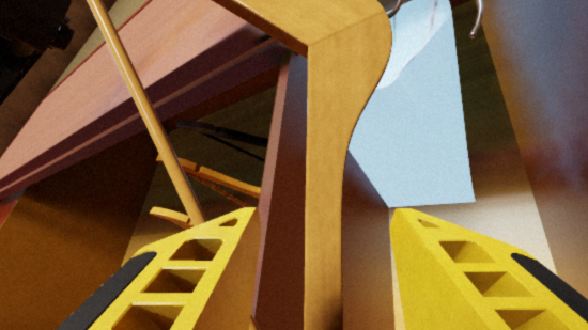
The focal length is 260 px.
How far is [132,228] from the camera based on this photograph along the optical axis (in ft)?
4.676

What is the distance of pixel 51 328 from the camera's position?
43.02 inches

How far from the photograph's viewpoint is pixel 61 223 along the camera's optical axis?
3.957 feet

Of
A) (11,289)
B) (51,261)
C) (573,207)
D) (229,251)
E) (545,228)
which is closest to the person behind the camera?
(229,251)

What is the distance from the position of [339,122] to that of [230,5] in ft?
0.330

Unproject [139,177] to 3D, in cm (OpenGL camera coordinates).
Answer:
(-84.6, -8.4, -152.0)

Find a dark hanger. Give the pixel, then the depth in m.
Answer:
(214, 130), 0.574 m

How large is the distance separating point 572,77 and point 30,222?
5.450ft

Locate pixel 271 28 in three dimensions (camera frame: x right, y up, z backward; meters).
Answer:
(-0.012, 0.080, -0.163)

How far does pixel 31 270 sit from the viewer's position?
109.5 centimetres

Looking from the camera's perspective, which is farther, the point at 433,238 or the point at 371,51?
the point at 371,51

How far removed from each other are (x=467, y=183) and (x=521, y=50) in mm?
249

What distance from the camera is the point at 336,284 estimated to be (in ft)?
0.460

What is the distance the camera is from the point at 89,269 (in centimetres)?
123.9

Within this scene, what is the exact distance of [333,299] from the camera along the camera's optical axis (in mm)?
139

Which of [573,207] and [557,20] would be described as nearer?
[557,20]

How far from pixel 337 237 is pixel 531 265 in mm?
93

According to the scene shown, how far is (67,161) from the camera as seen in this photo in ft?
2.694

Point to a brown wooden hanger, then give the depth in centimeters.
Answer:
[300,19], 15.6 centimeters
